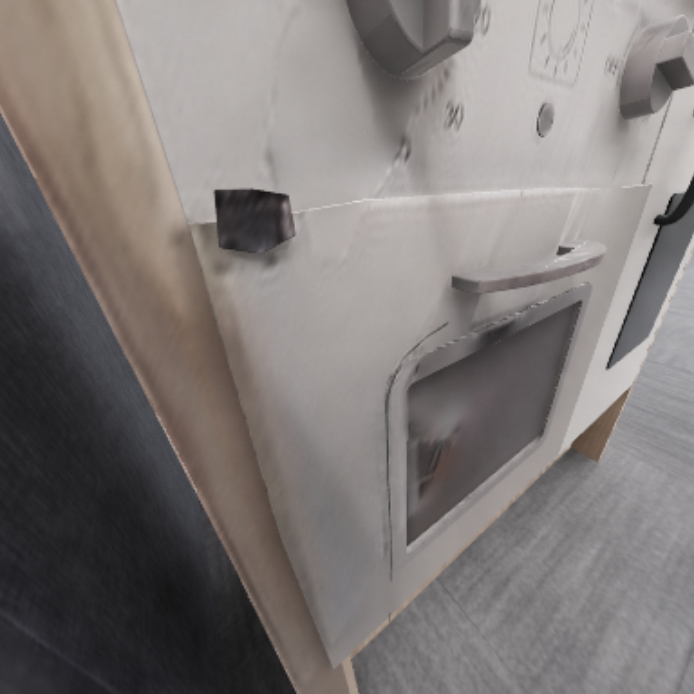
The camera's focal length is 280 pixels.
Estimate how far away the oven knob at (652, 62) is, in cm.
15.6
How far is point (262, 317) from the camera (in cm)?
9.0
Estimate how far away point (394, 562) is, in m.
0.204
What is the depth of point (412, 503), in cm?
19.6
